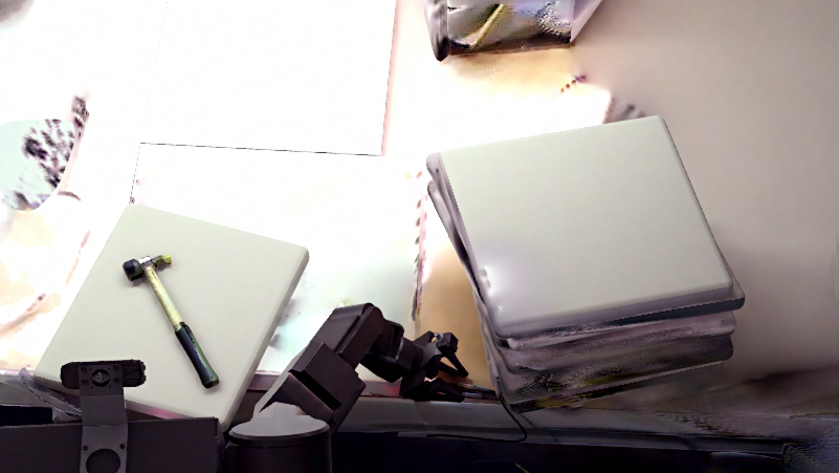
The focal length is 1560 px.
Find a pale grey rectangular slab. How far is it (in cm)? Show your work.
Pixel: (613, 195)
Edge pixels: (465, 246), (699, 202)
Size in the image = √((699 − 465)² + (246 − 202)²) = 238 px
True size ≈ 36.7 cm
Distance = focal length × true size ÷ size in the image = 1560 × 36.7 ÷ 238 = 240.6 cm
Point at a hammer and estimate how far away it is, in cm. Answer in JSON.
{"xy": [195, 350], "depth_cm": 251.1}
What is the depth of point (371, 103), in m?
2.832
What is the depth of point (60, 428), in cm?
183.5
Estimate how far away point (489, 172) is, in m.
2.392
